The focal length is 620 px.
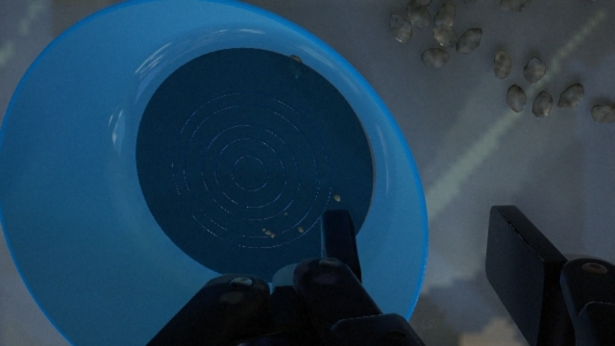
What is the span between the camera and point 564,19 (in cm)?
17.2

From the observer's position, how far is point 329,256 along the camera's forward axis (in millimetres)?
138

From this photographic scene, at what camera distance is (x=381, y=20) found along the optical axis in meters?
0.182

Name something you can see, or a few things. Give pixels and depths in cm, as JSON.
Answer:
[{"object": "small grey-brown pellets", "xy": [448, 38], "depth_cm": 17.9}]

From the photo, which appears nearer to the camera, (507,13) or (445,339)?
(507,13)

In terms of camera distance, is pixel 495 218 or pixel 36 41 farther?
pixel 36 41

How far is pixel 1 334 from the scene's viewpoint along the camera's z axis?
0.256 meters

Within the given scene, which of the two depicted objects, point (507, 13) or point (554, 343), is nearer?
point (554, 343)

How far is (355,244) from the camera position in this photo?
0.143 m

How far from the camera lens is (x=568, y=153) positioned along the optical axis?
0.183m

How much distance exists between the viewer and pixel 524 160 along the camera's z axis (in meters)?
0.186

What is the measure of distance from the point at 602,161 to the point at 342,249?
3.59 inches

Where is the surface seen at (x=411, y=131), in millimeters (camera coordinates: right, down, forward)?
(32, -13, 190)

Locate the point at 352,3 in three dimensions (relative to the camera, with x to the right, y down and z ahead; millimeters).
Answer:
(13, -50, 182)

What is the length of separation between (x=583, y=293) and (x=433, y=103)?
0.085 m

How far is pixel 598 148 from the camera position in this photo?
7.13 inches

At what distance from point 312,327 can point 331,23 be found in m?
0.100

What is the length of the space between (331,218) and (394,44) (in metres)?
0.059
